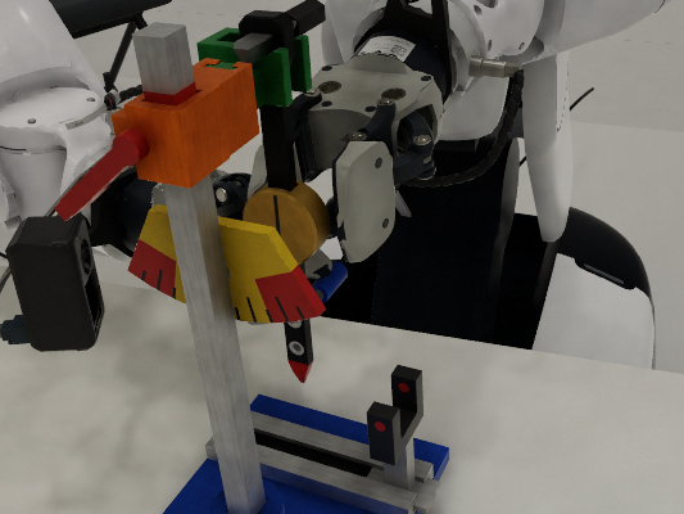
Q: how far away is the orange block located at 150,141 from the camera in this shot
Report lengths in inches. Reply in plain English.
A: That's 12.7 inches.
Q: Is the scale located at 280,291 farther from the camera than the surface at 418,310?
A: No
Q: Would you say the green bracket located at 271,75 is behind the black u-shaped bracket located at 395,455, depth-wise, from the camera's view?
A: No
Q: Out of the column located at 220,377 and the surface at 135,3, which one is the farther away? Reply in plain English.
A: The surface at 135,3 is further.
